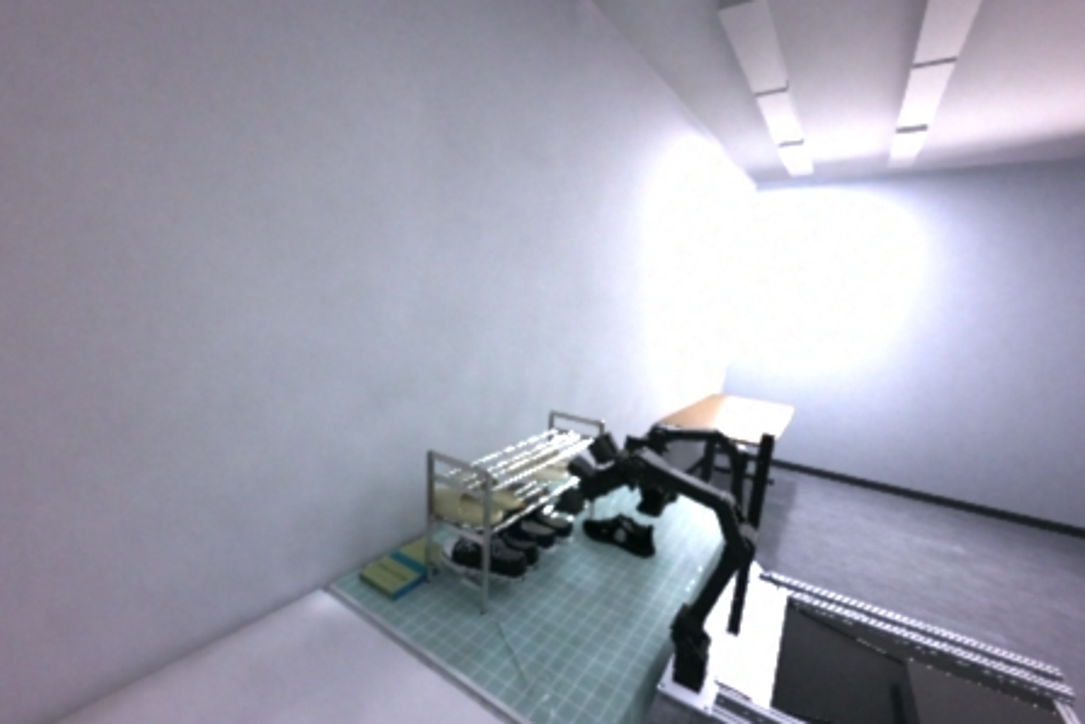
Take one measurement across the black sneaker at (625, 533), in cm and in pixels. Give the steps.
Actual span ≈ 25.1 cm
Opposite edges: (585, 519), (655, 544)
Span in pixels = sqrt((655 - 585)^2 + (544 - 519)^2) = 74 px
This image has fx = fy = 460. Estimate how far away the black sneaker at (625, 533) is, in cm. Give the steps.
Distance = focal length * actual span / span in pixels = 460 * 25.1 / 74 = 156.0 cm
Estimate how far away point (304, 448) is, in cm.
118.4
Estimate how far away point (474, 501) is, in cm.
135.0
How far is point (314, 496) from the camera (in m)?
1.23
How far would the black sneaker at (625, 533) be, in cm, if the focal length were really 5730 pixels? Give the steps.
Distance = focal length * actual span / span in pixels = 5730 * 25.1 / 74 = 1943.6 cm
